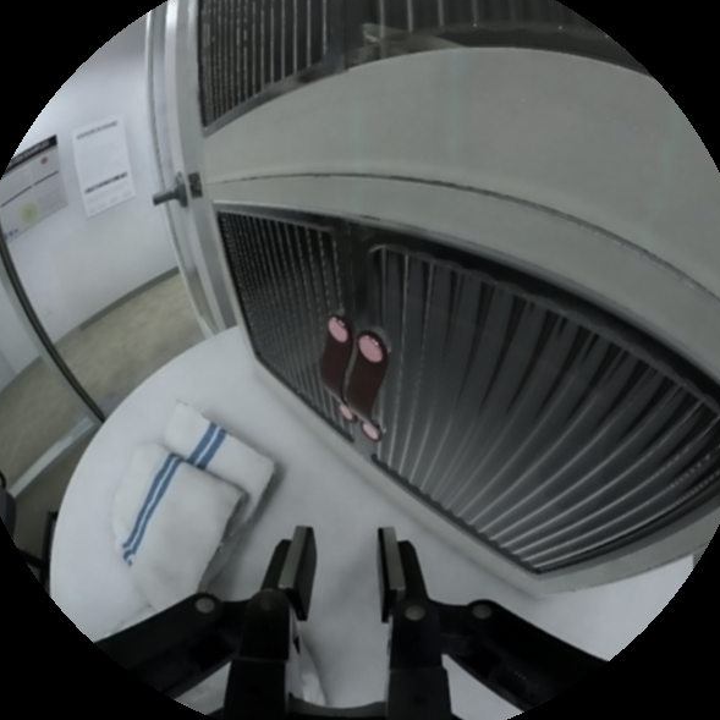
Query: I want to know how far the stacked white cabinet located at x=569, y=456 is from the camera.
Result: 3 in.
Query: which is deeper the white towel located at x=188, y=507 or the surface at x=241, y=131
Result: The white towel located at x=188, y=507.
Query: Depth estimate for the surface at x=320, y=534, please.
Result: 9 in.
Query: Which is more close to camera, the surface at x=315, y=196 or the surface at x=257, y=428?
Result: The surface at x=315, y=196.
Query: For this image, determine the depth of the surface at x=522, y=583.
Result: 6 in.
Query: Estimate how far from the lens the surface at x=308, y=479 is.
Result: 11 in.
